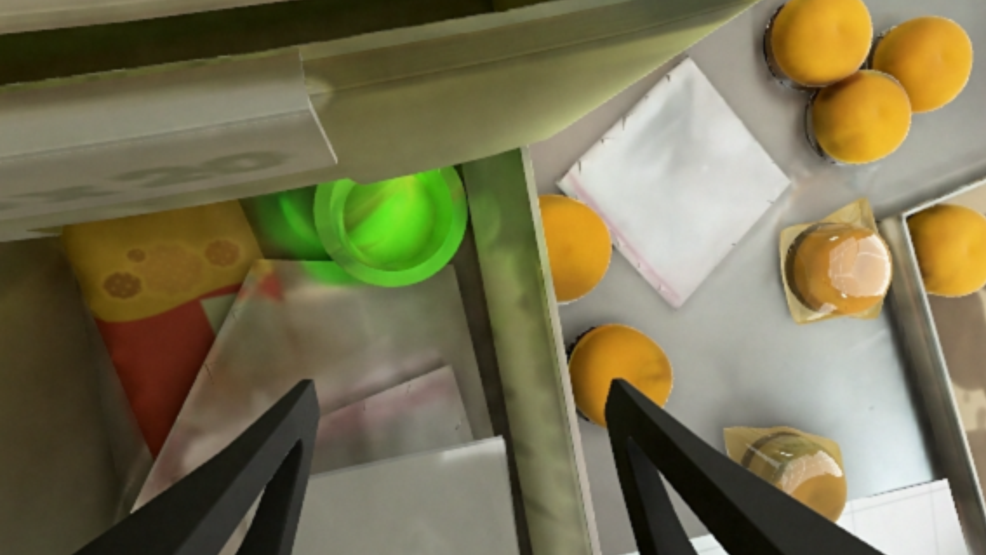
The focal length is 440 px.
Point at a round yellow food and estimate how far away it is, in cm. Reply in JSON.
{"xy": [962, 251], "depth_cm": 38.8}
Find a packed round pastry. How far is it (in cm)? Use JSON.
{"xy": [852, 275], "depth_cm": 37.3}
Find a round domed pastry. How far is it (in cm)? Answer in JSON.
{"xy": [816, 30], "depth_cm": 36.9}
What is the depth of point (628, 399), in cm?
10.9
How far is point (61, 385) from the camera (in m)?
0.198
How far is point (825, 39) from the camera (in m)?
0.370
